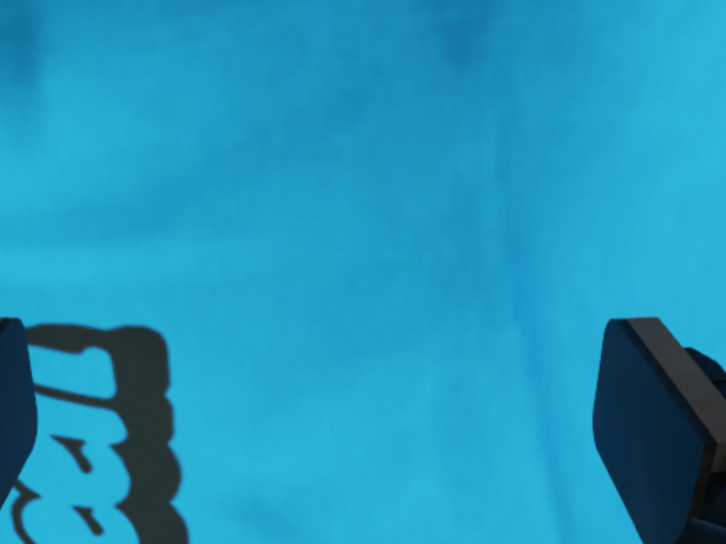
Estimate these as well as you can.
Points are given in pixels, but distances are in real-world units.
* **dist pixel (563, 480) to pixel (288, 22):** 14 centimetres
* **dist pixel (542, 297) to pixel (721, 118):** 6 centimetres
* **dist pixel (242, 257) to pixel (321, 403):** 4 centimetres
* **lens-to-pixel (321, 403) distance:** 21 centimetres
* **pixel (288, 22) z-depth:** 17 centimetres
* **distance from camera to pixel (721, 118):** 19 centimetres
